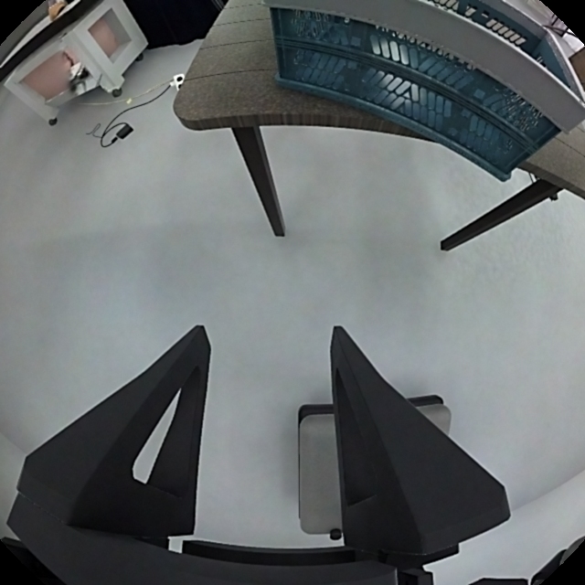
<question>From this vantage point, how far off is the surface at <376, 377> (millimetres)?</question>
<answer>62 mm</answer>
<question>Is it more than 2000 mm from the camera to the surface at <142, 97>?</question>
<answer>No</answer>
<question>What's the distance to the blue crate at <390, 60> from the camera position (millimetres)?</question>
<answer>160 mm</answer>
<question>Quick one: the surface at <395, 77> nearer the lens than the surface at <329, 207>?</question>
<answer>Yes</answer>
